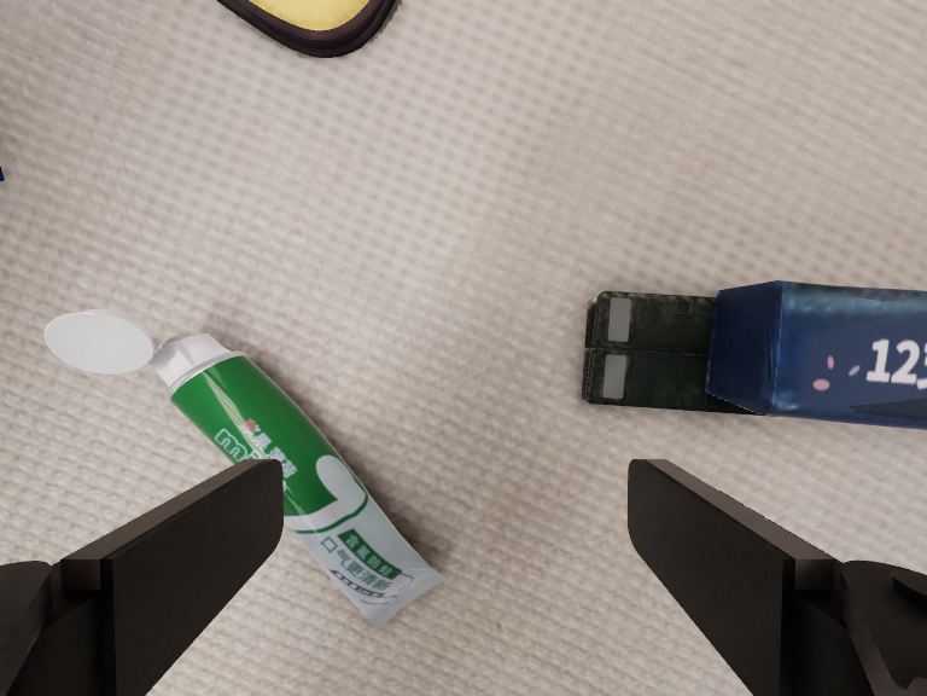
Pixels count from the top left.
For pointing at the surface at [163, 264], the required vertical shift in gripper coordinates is up.
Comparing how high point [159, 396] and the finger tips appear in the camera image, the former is higher.
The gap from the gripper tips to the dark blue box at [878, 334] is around 0.186 m.
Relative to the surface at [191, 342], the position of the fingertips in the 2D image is lower.
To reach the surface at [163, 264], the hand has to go left.
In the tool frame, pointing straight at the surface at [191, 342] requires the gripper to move up.
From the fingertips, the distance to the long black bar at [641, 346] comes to 0.137 m.
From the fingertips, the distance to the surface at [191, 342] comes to 0.156 m.
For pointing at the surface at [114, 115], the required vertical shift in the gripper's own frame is up.
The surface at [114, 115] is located 0.280 m from the end effector's fingertips.
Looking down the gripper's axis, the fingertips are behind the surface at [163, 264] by 0.103 m.
